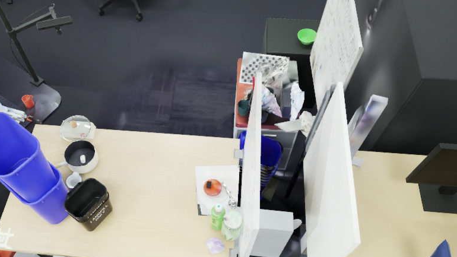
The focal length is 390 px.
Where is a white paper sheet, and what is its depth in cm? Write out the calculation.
Position in the image: (202, 202)
Endpoints: (195, 191), (237, 189)
Size in pixels = sqrt((237 - 195)^2 + (191 - 189)^2) = 42 px
Actual size ≈ 21.2 cm
Depth = focal length * actual size / size in pixels = 390 * 21.2 / 42 = 196.9 cm
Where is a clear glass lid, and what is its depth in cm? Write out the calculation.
Position in the image: (67, 130)
Endpoints: (60, 131), (90, 125)
Size in pixels = sqrt((90 - 60)^2 + (131 - 125)^2) = 31 px
Actual size ≈ 16.8 cm
Depth = focal length * actual size / size in pixels = 390 * 16.8 / 31 = 211.4 cm
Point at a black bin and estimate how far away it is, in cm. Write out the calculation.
Position in the image: (80, 196)
Endpoints: (70, 213), (100, 182)
Size in pixels = sqrt((100 - 70)^2 + (213 - 182)^2) = 43 px
Actual size ≈ 21.0 cm
Depth = focal length * actual size / size in pixels = 390 * 21.0 / 43 = 190.5 cm
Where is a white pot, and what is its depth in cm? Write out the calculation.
Position in the image: (92, 156)
Endpoints: (65, 149), (92, 169)
Size in pixels = sqrt((92 - 65)^2 + (169 - 149)^2) = 34 px
Actual size ≈ 17.8 cm
Depth = focal length * actual size / size in pixels = 390 * 17.8 / 34 = 204.2 cm
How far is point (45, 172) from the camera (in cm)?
156.9
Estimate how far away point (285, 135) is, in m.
2.452
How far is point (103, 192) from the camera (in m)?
1.844
